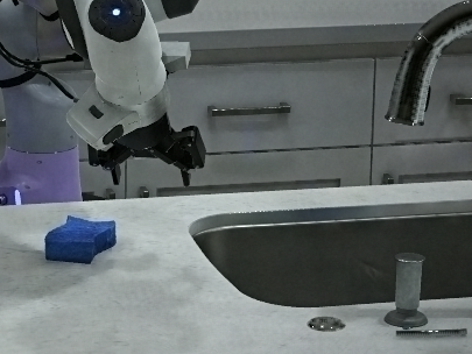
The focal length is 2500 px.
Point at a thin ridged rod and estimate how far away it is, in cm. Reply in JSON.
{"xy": [425, 332], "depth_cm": 297.1}
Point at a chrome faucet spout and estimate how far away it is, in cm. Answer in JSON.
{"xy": [422, 66], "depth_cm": 297.1}
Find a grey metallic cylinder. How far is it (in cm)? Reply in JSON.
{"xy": [409, 260], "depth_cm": 299.6}
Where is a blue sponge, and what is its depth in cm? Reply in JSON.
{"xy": [90, 239], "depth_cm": 324.7}
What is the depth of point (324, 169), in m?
4.716
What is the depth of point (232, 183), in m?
4.683
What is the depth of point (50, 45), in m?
3.721
